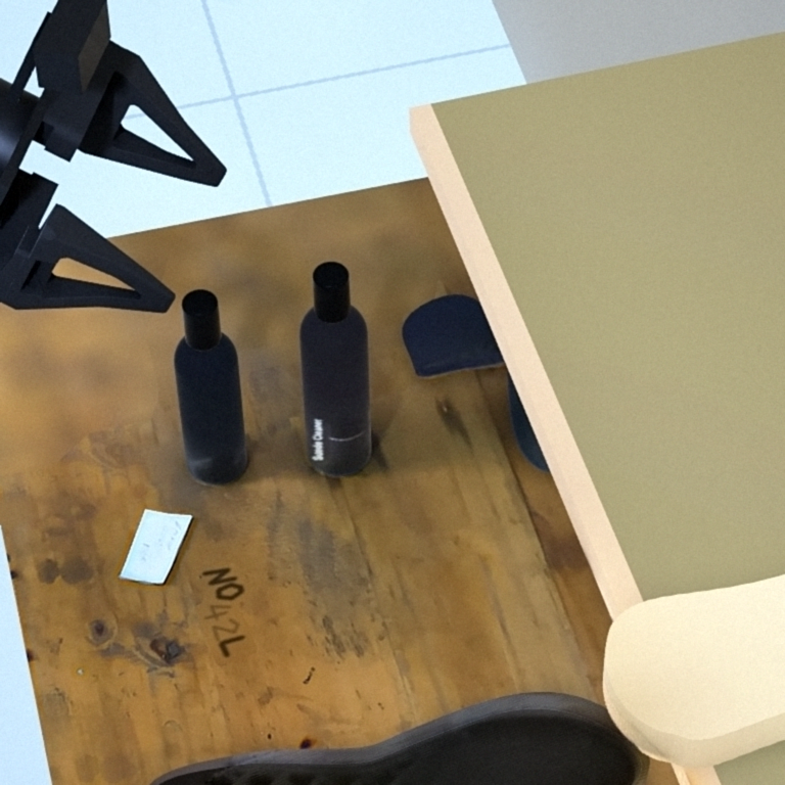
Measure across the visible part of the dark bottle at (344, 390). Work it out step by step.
Actual span ≈ 4.0 cm
Edge pixels: (302, 392), (369, 389)
Span in pixels = √((369 - 302)² + (392 - 389)²) = 67 px
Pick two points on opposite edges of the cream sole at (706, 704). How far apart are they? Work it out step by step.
Actual span ≈ 7.9 cm
Edge pixels: (686, 594), (717, 764)
Span in pixels = √((717 - 686)² + (764 - 594)²) = 173 px
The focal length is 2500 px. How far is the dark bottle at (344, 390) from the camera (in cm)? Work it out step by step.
Distance = focal length · actual span / span in pixels = 2500 · 4.0 / 67 = 149.3 cm
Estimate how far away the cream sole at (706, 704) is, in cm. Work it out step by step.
Distance = focal length · actual span / span in pixels = 2500 · 7.9 / 173 = 114.2 cm
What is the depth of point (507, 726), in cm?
138.8
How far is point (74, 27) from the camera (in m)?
1.164
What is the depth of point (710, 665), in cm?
108.6
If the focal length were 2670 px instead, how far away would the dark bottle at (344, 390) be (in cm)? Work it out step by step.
Distance = focal length · actual span / span in pixels = 2670 · 4.0 / 67 = 159.4 cm
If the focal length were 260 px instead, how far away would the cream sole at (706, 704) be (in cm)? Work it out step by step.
Distance = focal length · actual span / span in pixels = 260 · 7.9 / 173 = 11.9 cm
